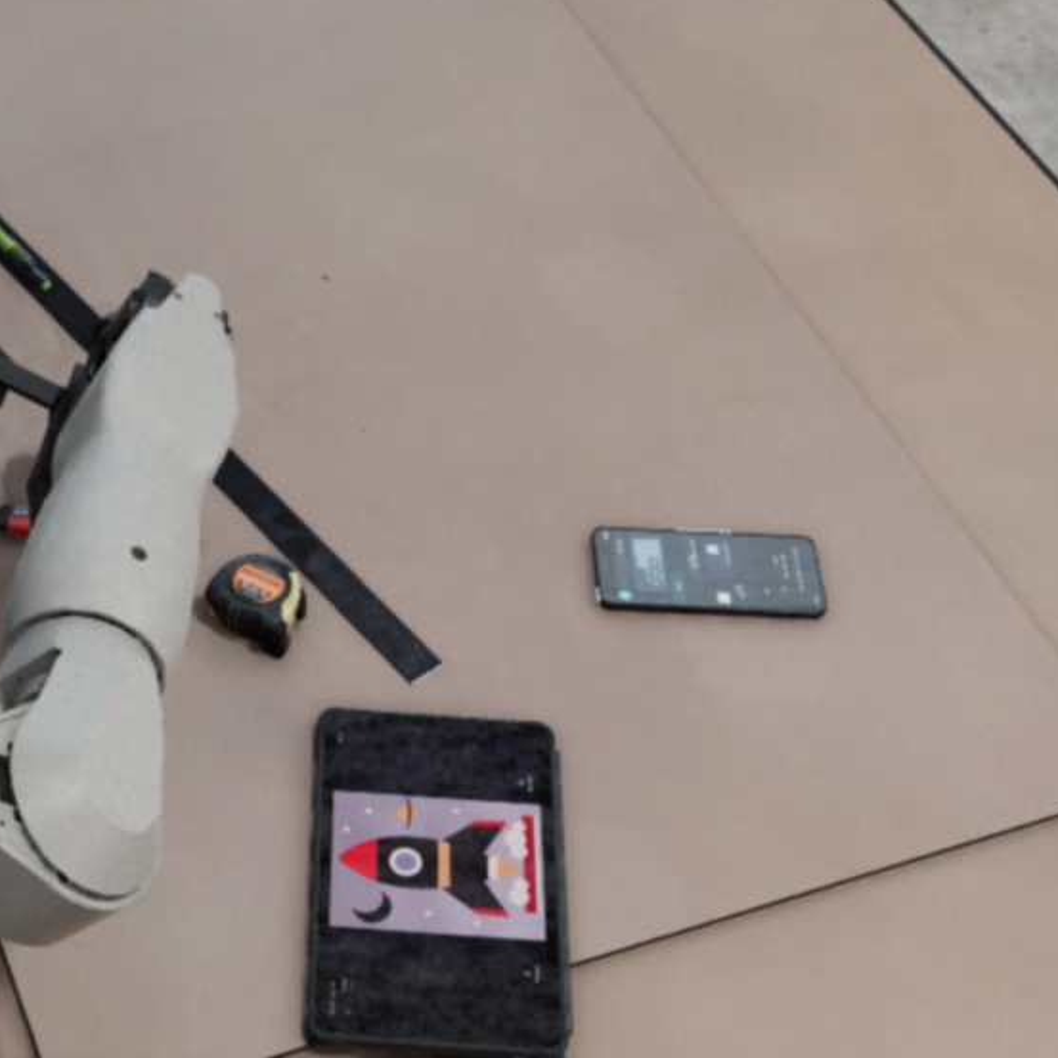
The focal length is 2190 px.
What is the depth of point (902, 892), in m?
1.50
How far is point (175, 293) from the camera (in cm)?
143.4
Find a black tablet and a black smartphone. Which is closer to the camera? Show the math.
Black tablet: pixel (396, 831), depth ≈ 148.8 cm
Black smartphone: pixel (726, 580), depth ≈ 165.5 cm
Comparison: 148.8 < 165.5
Closer: black tablet
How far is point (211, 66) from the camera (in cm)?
203.8
